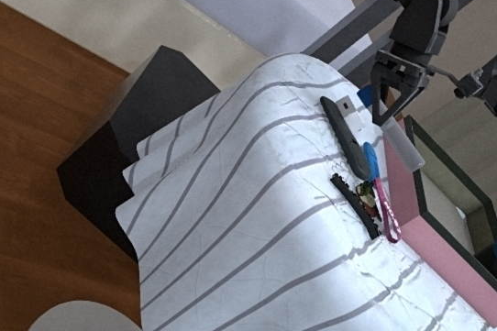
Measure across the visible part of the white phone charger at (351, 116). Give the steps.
True size ≈ 6.2 cm
Endpoints: (341, 98), (359, 130)
Size in the image = √((359 - 341)² + (130 - 98)²) = 37 px
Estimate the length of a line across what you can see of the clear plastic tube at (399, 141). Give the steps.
True size ≈ 7.8 cm
Endpoints: (386, 123), (418, 168)
Size in the image = √((418 - 386)² + (168 - 123)²) = 55 px
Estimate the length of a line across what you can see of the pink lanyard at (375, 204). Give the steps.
True size ≈ 9.4 cm
Endpoints: (365, 180), (391, 242)
Size in the image = √((391 - 365)² + (242 - 180)²) = 67 px
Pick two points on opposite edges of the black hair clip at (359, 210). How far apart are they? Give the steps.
True size ≈ 10.0 cm
Endpoints: (334, 174), (378, 236)
Size in the image = √((378 - 334)² + (236 - 174)²) = 76 px
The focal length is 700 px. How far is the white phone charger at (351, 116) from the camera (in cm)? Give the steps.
Depth = focal length × true size / size in the image = 700 × 6.2 / 37 = 117.3 cm
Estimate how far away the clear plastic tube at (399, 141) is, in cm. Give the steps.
Depth = focal length × true size / size in the image = 700 × 7.8 / 55 = 99.3 cm
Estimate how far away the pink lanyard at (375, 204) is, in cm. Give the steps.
Depth = focal length × true size / size in the image = 700 × 9.4 / 67 = 98.2 cm
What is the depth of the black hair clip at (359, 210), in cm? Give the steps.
Depth = focal length × true size / size in the image = 700 × 10.0 / 76 = 92.1 cm
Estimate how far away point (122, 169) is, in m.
1.587
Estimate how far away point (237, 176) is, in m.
0.930
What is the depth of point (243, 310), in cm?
87.9
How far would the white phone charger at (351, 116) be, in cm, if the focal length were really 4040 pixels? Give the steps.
Depth = focal length × true size / size in the image = 4040 × 6.2 / 37 = 677.0 cm
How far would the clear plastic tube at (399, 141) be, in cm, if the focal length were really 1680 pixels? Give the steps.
Depth = focal length × true size / size in the image = 1680 × 7.8 / 55 = 238.3 cm
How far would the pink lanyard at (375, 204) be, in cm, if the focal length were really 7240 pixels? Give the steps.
Depth = focal length × true size / size in the image = 7240 × 9.4 / 67 = 1015.8 cm
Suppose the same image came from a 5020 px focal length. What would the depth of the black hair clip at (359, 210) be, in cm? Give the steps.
Depth = focal length × true size / size in the image = 5020 × 10.0 / 76 = 660.5 cm
